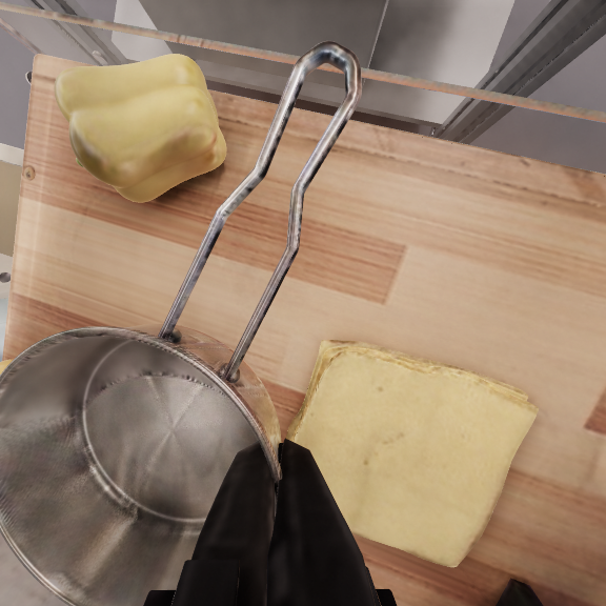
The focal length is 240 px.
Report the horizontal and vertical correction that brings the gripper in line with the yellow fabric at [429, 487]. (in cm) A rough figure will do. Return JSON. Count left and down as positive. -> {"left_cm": -8, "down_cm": 5}
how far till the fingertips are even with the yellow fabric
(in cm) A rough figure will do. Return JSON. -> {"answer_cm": 4}
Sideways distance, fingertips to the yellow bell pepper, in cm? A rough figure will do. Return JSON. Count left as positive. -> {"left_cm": 5}
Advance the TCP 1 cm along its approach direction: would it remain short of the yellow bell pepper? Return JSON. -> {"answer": true}
